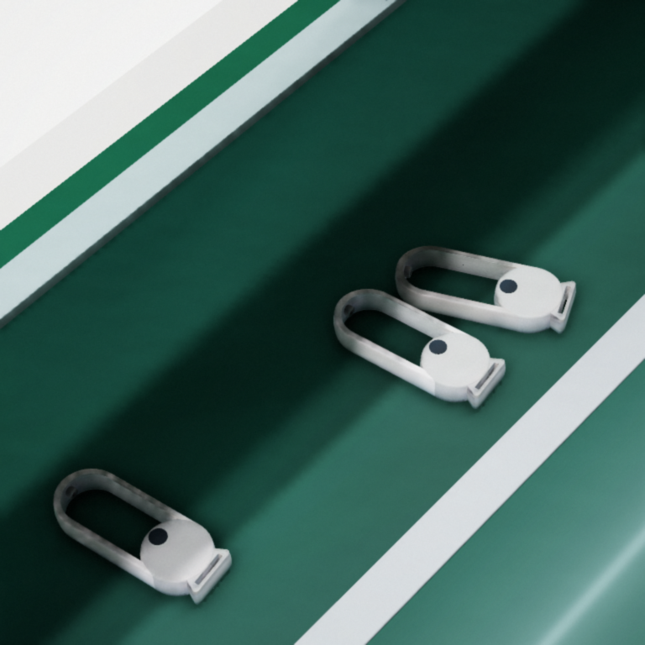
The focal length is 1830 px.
The white belt strip at (552, 428) lies at roughly 1.37 metres from the camera.
The spot at (255, 357) is at a depth of 1.44 metres.
The spot at (621, 147) lies at roughly 1.56 metres from the camera.
From the viewpoint of this photo, the spot at (524, 431) is 1.37 metres away.
The spot at (97, 167) lies at roughly 1.57 metres from the camera.
